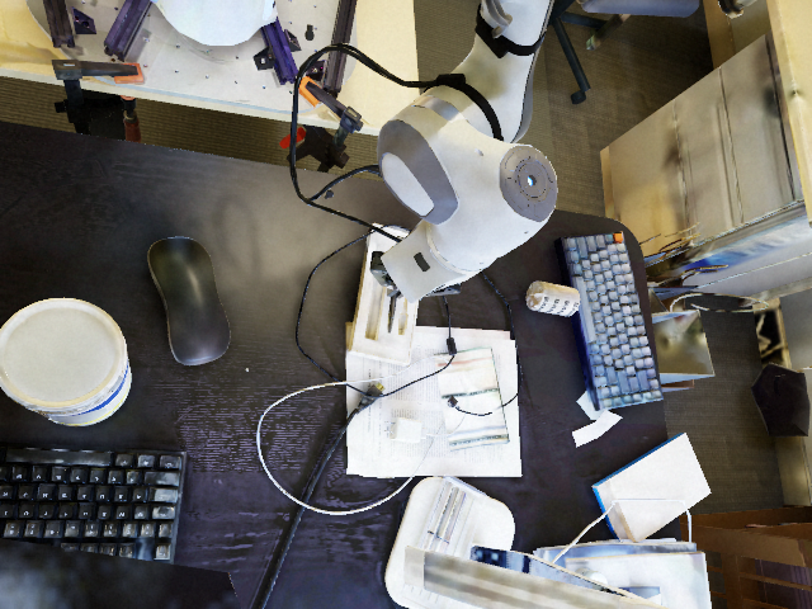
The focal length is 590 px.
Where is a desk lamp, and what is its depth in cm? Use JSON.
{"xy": [538, 581], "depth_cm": 58.3}
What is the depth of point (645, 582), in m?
0.917
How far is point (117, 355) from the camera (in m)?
0.558
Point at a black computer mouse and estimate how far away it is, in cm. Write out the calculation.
Location: (196, 286)
Edge pixels: (173, 237), (207, 362)
Apparent span = √((207 - 173)² + (362 - 237)²) = 130 px
Real span ≈ 16.8 cm
Distance = focal length × real span / apparent span = 590 × 16.8 / 130 = 76.2 cm
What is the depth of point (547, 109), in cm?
215.3
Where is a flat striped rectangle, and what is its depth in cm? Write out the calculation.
Location: (478, 387)
Edge pixels: (461, 350), (480, 446)
Apparent span = √((480 - 461)² + (446 - 350)²) = 98 px
Real span ≈ 14.9 cm
Distance = focal length × real span / apparent span = 590 × 14.9 / 98 = 89.7 cm
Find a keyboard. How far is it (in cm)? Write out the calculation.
Location: (610, 319)
Edge pixels: (589, 234), (627, 405)
Apparent span = √((627 - 589)² + (405 - 234)²) = 175 px
Real span ≈ 30.2 cm
Distance = focal length × real span / apparent span = 590 × 30.2 / 175 = 101.8 cm
